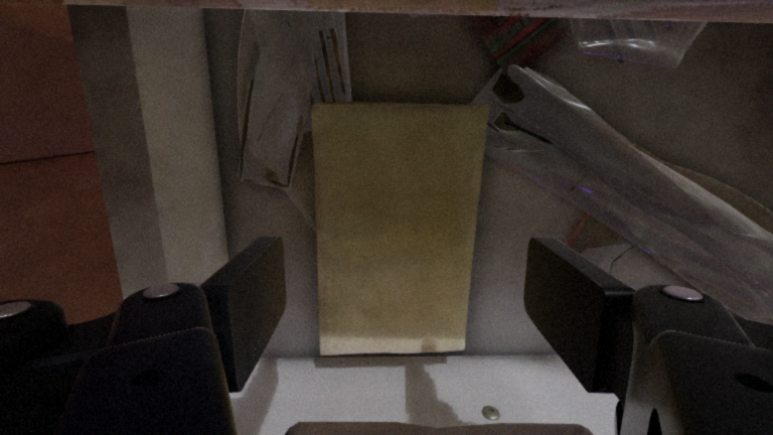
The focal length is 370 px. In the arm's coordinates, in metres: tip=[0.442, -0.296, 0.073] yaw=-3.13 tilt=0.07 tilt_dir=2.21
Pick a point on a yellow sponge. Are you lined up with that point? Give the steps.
Yellow sponge: at (402, 245)
Going straight down, the gripper lands at: (395, 221)
Error right in the picture ≈ 0.003 m
Error up in the picture ≈ -0.011 m
Picture right, in the arm's axes = (cos(yaw), sin(yaw)) = (cos(-3.13), sin(-3.13)) = (-1.000, -0.012)
Picture up, in the arm's axes = (-sin(yaw), cos(yaw)) = (0.012, -1.000)
Move = error right × picture right + error up × picture up = 0.003 × (-1.000, -0.012) + (-0.011) × (0.012, -1.000) = (-0.003, 0.011) m
Target = tip + move = (0.442, -0.296) + (-0.003, 0.011) = (0.439, -0.285) m
Distance to move = √((-0.003)² + 0.011²) = 0.011 m
Lined up (within 0.02 m)? 0.011 < 0.02, so yes
